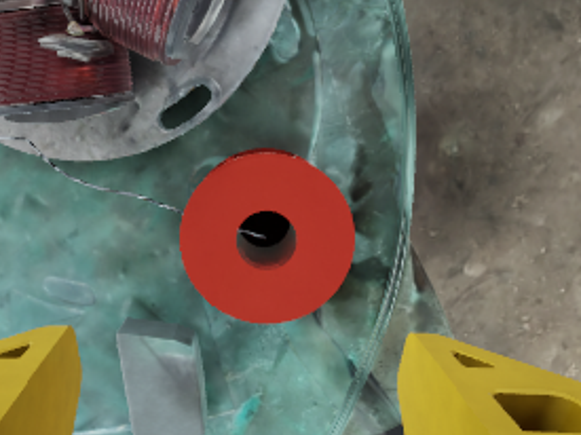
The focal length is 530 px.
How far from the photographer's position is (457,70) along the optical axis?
2.041 feet

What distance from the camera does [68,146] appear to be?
5.95 inches

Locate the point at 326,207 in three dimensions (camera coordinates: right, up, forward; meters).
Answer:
(0.008, 0.003, 0.140)

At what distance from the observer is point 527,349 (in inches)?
27.23

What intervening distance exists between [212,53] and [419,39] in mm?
518

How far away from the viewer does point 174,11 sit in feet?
0.361

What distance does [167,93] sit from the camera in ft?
0.482

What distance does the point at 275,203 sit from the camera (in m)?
0.139

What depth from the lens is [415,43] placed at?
0.613m

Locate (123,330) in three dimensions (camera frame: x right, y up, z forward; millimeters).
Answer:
(-52, -34, 156)

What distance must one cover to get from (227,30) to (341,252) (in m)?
0.067

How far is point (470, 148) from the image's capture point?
2.099 feet

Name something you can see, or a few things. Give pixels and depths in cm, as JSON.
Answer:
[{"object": "red solder spool", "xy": [233, 279], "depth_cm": 14.2}, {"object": "grey block", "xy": [159, 370], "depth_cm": 15.7}]
